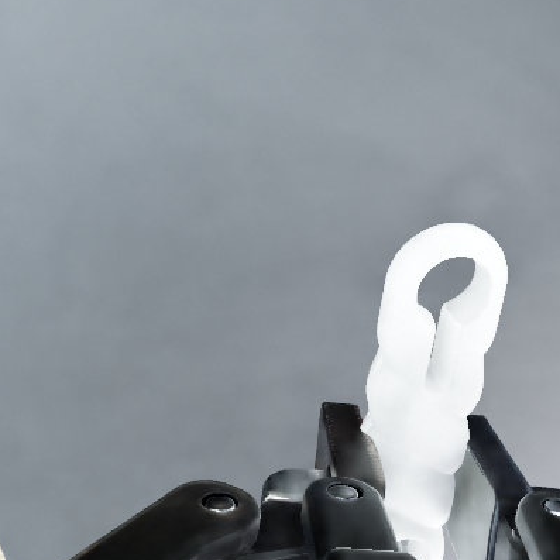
Please report the distance between the lens and the bottle brush at column 408, row 428.
Answer: about 0.145 m
From where this photo was taken, how far away is pixel column 119, row 538?
Answer: about 0.106 m
If I'm looking through this camera, how far away is pixel column 337, row 123?
Answer: about 0.185 m
